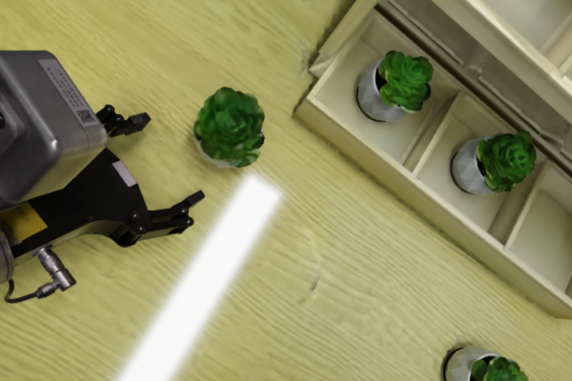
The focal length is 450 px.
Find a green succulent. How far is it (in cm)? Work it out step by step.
Location: (237, 146)
Edge pixels: (218, 167), (241, 92)
Size in the image = √((241 - 218)² + (167 - 92)²) = 78 px
Actual size ≈ 7.4 cm
Distance from the camera = focal length × actual size / size in the image = 450 × 7.4 / 78 = 42.7 cm
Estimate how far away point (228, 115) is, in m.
0.383
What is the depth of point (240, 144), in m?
0.394
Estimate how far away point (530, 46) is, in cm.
32.8
